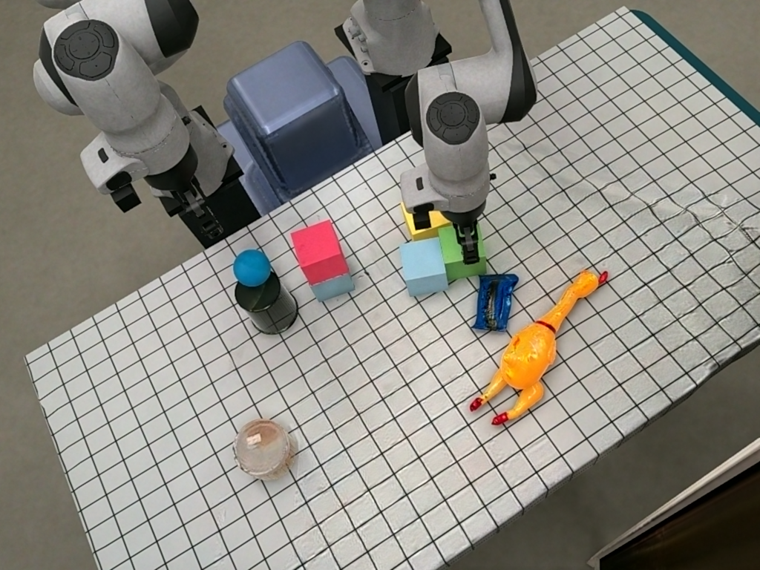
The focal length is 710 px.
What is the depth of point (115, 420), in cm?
125.8
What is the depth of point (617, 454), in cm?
179.9
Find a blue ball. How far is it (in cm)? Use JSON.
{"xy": [251, 266], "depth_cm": 116.2}
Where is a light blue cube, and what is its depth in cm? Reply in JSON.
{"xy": [416, 271], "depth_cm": 120.8}
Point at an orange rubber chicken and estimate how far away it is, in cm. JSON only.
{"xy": [519, 362], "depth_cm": 111.3}
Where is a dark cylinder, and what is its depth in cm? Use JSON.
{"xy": [266, 314], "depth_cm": 120.8}
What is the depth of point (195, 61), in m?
2.596
